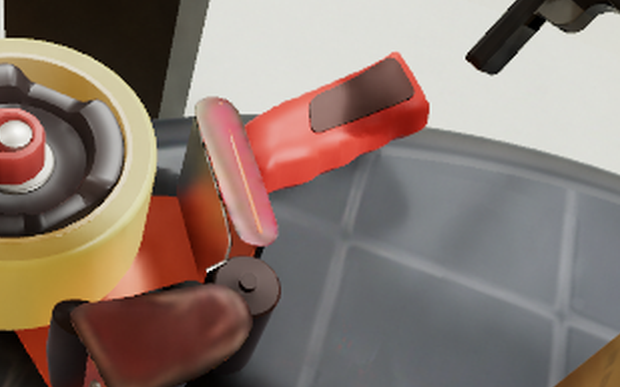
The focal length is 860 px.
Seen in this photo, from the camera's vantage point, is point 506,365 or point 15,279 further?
point 506,365

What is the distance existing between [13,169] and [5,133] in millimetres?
13

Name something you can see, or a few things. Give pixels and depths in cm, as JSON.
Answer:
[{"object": "red tape dispenser", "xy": [193, 289], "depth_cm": 27.5}]

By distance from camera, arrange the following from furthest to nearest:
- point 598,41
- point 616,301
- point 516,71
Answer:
1. point 598,41
2. point 516,71
3. point 616,301

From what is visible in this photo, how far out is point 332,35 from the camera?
1447 mm

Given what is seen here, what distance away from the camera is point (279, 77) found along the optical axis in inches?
53.73

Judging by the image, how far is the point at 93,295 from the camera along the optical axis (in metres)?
0.309

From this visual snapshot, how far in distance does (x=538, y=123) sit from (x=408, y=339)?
3.803 feet

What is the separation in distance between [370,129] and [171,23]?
0.929ft

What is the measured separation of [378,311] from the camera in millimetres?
364

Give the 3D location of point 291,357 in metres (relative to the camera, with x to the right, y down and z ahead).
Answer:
(-0.007, 0.065, 0.342)

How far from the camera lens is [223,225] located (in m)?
0.303

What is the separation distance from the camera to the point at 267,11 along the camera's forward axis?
1.440 m

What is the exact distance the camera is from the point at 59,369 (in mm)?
283

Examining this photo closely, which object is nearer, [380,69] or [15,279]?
[15,279]

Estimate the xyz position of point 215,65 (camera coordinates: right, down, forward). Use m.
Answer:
(-0.148, -0.202, 1.344)

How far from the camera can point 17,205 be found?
11.50 inches

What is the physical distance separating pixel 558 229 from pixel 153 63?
34.2cm
